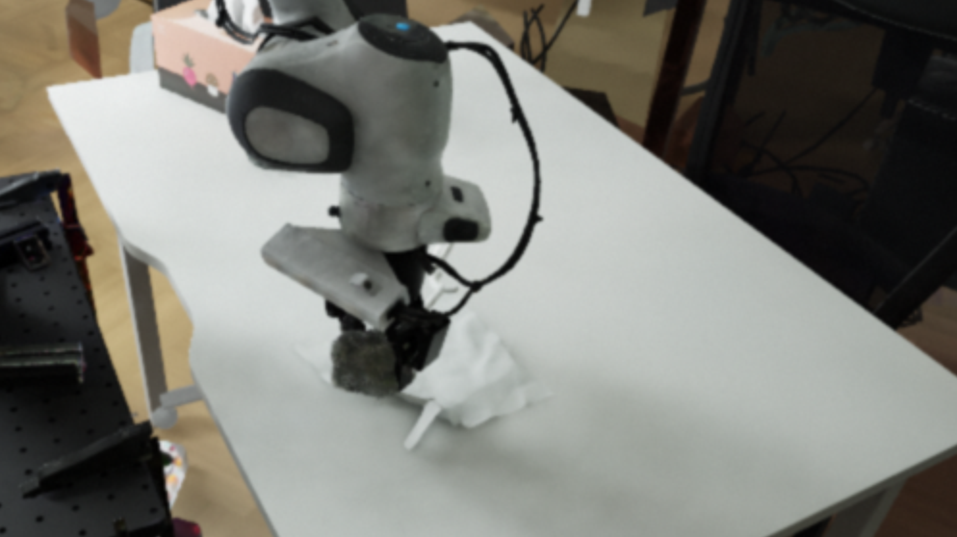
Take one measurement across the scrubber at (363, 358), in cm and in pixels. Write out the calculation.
Actual size ≈ 5.9 cm
Edges: (363, 331), (363, 392)
Size in the image = 392 - 331 = 61 px
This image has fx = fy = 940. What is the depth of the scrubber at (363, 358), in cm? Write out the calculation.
Distance = focal length * actual size / size in the image = 940 * 5.9 / 61 = 90.9 cm
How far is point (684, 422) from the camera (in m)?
1.02
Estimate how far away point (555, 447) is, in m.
0.98
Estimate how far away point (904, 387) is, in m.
1.09
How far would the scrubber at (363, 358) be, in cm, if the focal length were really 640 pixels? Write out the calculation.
Distance = focal length * actual size / size in the image = 640 * 5.9 / 61 = 61.9 cm
